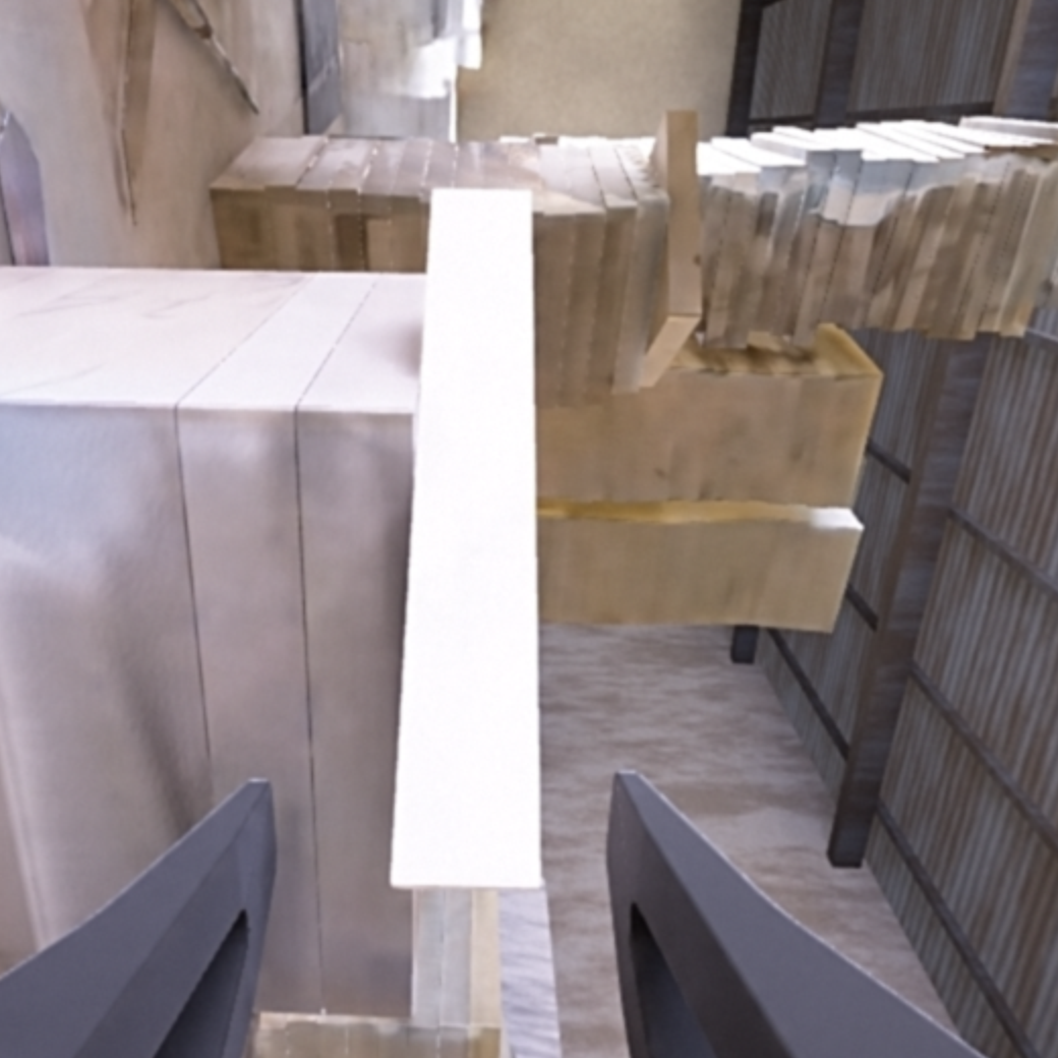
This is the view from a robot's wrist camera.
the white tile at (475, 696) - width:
0.6 inches
